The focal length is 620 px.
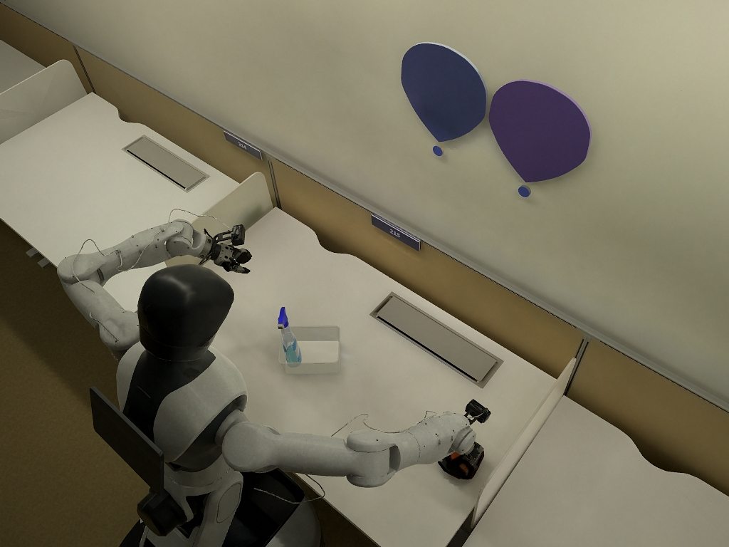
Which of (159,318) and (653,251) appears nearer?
(159,318)

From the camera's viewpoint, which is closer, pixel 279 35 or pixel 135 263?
pixel 135 263

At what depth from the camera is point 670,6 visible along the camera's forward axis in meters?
1.187

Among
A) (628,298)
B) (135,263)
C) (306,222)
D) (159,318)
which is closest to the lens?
(159,318)

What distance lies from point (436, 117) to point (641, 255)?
0.678 metres

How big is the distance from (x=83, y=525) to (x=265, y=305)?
1.269m

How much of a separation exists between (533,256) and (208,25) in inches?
56.66

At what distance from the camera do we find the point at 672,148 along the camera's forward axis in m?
1.371

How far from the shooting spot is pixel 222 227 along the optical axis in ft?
8.196

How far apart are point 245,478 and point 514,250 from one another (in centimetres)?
140.0

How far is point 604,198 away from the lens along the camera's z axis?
5.185 feet

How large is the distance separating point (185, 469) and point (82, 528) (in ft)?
4.150

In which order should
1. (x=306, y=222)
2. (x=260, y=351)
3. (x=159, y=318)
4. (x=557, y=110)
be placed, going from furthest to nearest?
(x=306, y=222)
(x=260, y=351)
(x=557, y=110)
(x=159, y=318)

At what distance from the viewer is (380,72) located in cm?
182.7

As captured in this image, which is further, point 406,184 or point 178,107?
point 178,107

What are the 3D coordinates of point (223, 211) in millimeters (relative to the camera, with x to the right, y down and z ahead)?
(-564, -249, 2459)

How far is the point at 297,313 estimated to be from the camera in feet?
7.637

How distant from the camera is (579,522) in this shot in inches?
73.62

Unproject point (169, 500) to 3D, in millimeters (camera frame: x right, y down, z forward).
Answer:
(-563, 653, 1775)

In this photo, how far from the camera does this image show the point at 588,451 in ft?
6.591

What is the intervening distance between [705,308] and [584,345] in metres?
0.420

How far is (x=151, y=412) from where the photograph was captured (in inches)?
57.22

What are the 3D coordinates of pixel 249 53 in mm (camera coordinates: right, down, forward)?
(-412, -787, 2207)
